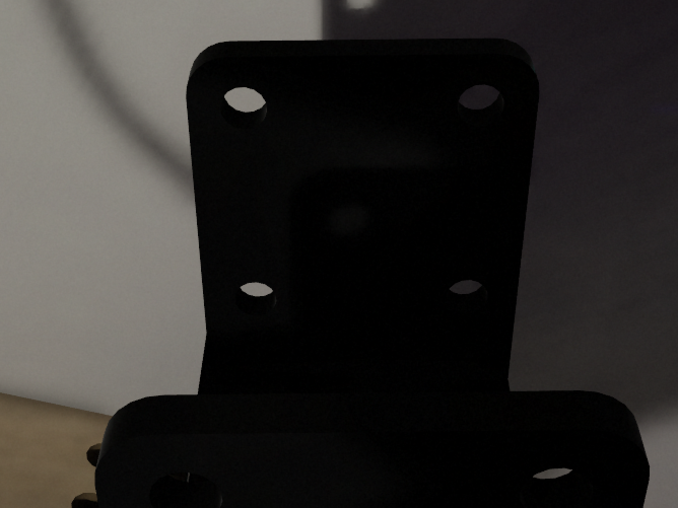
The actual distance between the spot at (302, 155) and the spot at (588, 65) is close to 0.130 m.
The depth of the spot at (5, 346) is 0.357 m.
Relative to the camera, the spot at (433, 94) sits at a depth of 0.185 m.
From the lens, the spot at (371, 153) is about 0.191 m away.
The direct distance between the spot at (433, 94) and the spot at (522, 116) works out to 0.015 m.
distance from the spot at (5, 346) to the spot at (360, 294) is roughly 0.185 m
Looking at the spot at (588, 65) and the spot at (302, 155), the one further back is the spot at (588, 65).
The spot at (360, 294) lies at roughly 0.207 m from the camera.
